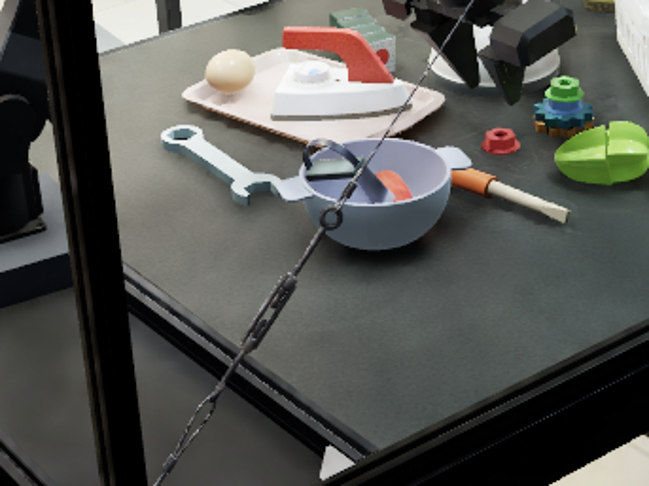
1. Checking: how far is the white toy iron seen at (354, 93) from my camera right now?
1.48 meters
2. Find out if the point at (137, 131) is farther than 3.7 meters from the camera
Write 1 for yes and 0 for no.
0
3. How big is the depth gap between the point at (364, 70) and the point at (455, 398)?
0.39 meters
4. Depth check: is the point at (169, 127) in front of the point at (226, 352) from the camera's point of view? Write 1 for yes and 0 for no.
0
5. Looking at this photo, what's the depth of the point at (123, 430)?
0.86 meters
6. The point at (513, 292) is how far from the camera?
1.21 meters
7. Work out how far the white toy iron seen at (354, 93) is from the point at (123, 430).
0.68 meters
